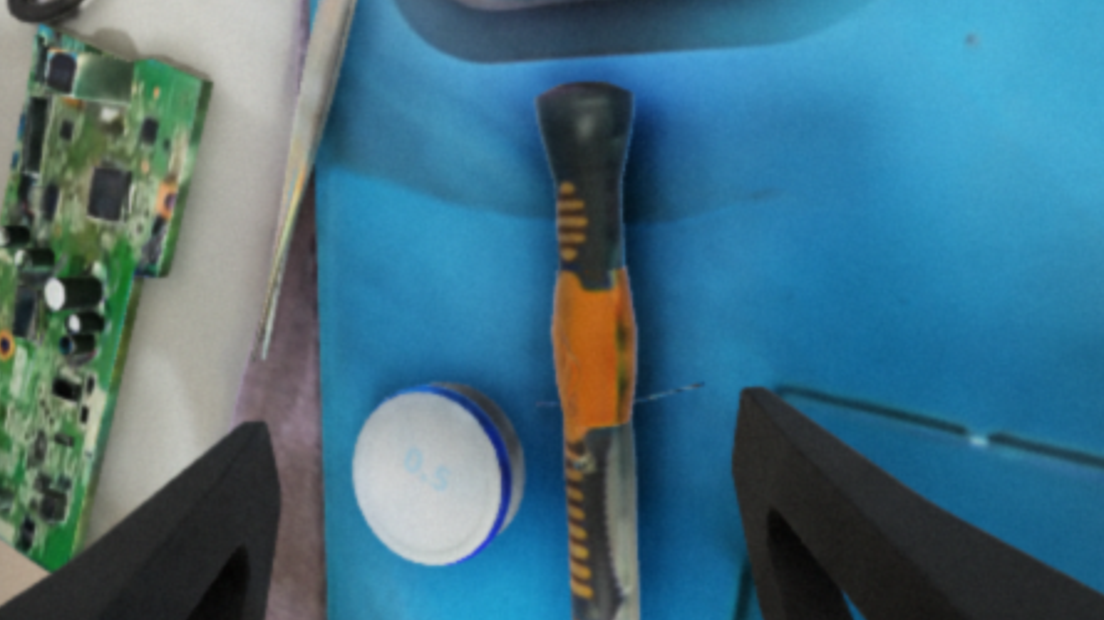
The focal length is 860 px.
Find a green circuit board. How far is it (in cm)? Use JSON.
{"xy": [105, 137], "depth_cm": 22.6}
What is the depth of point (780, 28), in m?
0.15
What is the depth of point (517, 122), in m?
0.17
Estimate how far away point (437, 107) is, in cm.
18.2
